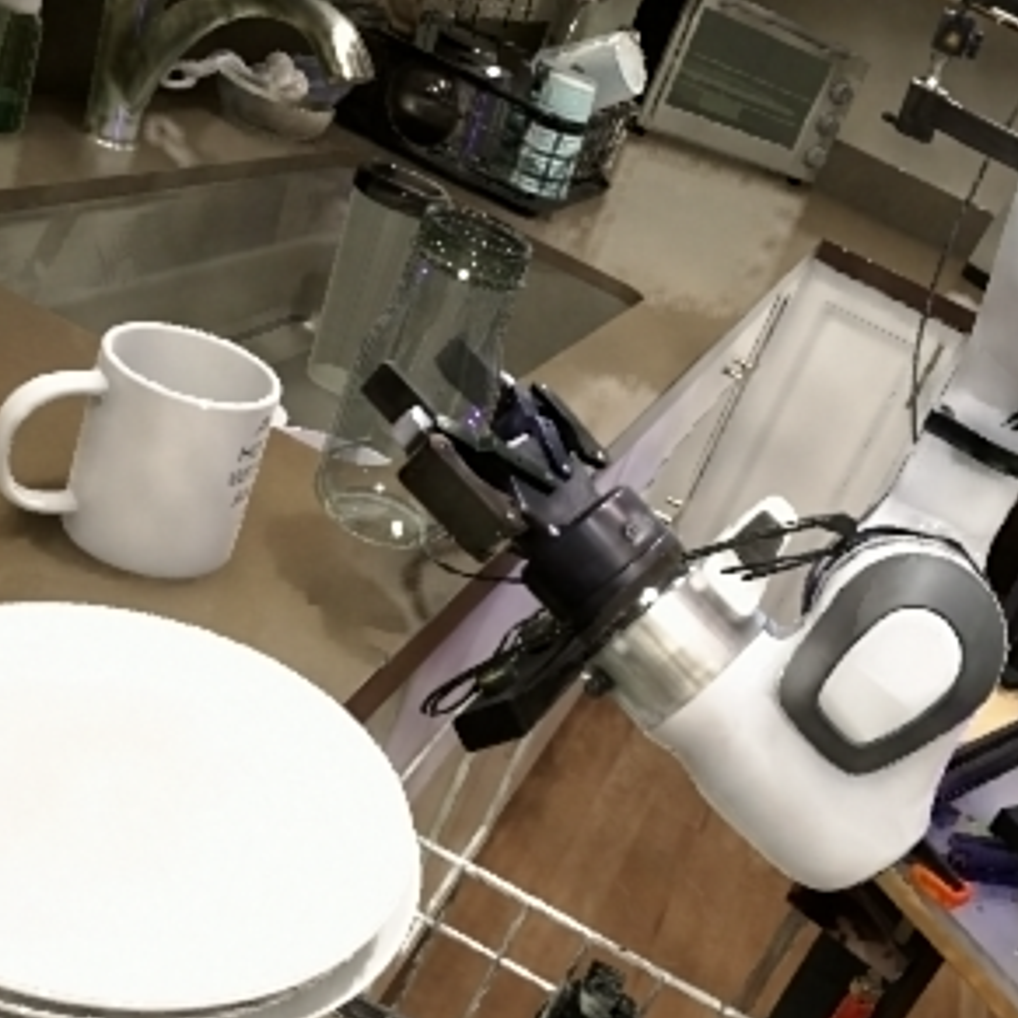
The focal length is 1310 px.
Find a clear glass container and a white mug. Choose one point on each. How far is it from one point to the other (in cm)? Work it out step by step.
Clear glass container: at (449, 260), depth ≈ 62.0 cm
White mug: at (190, 470), depth ≈ 59.9 cm
Difference across the image ≈ 15.3 cm
Depth difference = 62.0 - 59.9 = 2.1 cm
Distance = √(difference across the image² + depth difference²) = √(15.3² + 2.1²) = 15.4 cm
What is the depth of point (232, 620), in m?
0.62
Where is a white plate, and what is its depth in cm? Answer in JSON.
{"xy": [138, 879], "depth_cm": 42.3}
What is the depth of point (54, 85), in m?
1.20
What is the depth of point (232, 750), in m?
0.50
